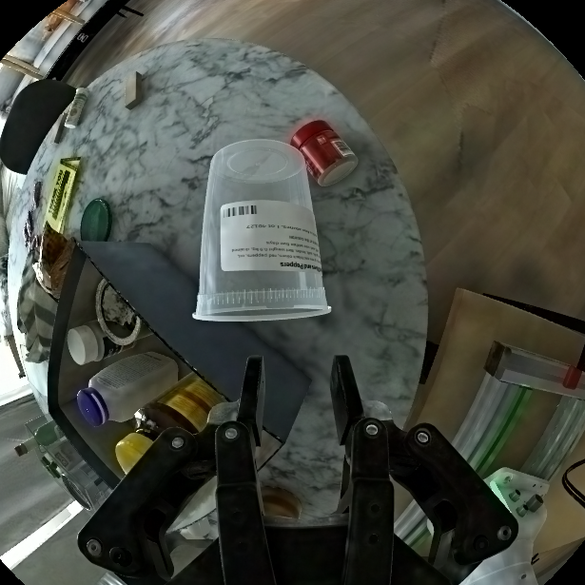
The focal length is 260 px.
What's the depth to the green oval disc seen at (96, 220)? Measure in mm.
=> roughly 316 mm
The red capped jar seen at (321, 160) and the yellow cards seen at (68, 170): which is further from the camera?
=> the yellow cards
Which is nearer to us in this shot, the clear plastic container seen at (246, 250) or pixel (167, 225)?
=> the clear plastic container seen at (246, 250)
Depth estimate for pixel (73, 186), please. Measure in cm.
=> roughly 33.5 cm
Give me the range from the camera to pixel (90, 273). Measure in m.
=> roughly 0.233 m
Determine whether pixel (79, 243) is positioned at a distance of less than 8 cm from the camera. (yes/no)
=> no
